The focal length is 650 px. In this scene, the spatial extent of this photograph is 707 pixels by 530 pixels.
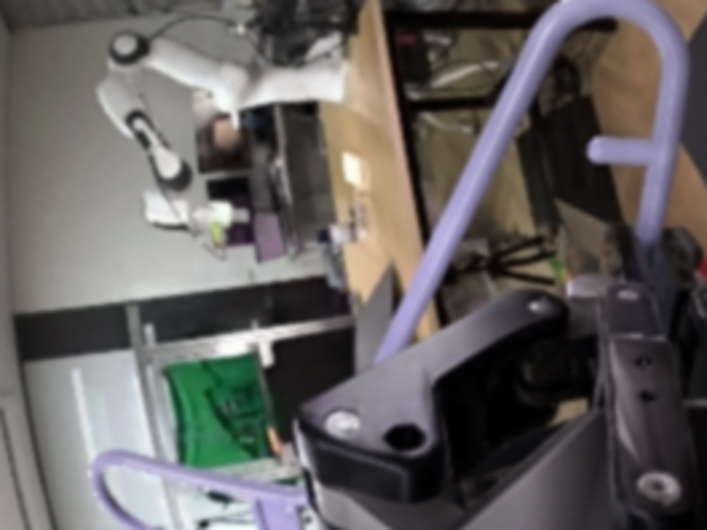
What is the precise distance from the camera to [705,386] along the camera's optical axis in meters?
0.106

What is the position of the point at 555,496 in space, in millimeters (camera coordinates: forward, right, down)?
(80, 26, 32)

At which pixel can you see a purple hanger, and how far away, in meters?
(502, 127), 0.141 meters

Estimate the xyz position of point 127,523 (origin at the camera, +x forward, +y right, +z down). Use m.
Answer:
(0.259, -0.103, 0.112)

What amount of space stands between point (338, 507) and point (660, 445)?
4.8cm

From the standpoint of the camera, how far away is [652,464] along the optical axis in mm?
74

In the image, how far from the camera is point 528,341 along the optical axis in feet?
0.375

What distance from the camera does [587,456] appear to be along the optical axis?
0.283ft

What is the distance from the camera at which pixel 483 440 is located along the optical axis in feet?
0.382

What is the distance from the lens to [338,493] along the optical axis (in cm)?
9.3

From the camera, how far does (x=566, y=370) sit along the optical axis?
124 millimetres

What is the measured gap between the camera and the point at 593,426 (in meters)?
0.092
